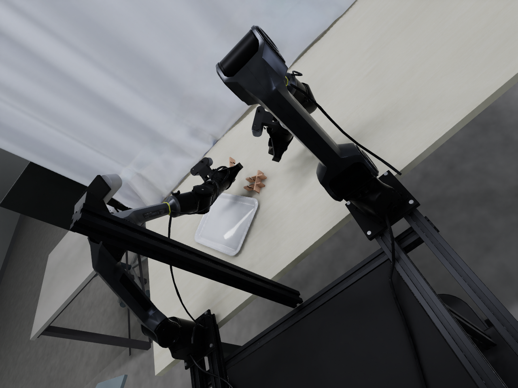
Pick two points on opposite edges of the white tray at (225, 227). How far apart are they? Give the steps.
Real span ≈ 19.4 cm
Edges: (214, 249), (236, 195)
Span in pixels = √((236 - 214)² + (249 - 195)²) = 58 px
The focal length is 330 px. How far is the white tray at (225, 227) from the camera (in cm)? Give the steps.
Distance = focal length × real span / span in pixels = 330 × 19.4 / 58 = 110.4 cm
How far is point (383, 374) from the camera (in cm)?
59.3
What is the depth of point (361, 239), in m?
1.58
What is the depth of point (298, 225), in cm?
88.4
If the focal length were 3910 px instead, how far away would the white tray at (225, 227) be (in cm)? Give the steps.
Distance = focal length × real span / span in pixels = 3910 × 19.4 / 58 = 1307.8 cm
